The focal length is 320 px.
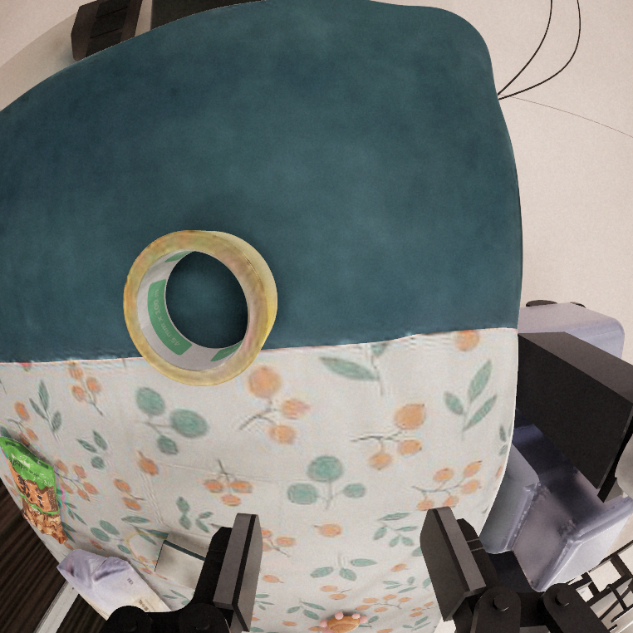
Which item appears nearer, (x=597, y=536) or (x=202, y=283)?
(x=202, y=283)

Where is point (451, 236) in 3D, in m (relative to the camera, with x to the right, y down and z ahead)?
(0.098, -0.058, 0.217)

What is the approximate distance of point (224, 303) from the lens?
231mm

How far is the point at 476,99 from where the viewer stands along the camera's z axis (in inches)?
7.47

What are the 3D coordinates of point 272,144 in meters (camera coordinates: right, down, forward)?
(-0.031, -0.121, 0.204)

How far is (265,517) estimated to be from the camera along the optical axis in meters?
0.283

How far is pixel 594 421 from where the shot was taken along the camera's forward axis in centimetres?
32.5

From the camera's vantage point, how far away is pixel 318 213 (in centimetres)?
21.5

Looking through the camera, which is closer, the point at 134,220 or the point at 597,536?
the point at 134,220

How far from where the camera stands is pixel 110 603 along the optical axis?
266 millimetres

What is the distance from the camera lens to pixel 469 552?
2.75 inches

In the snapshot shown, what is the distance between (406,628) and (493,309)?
1.866 feet

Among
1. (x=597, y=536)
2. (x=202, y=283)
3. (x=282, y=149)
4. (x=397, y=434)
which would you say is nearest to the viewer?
(x=282, y=149)

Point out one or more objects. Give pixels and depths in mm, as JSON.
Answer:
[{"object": "toy turtle", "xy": [352, 624], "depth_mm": 323}]

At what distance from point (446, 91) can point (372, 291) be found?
0.167 meters

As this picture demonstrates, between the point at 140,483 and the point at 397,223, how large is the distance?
1.150 ft

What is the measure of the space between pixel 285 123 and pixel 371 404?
0.222 m

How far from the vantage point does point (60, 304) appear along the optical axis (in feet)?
0.767
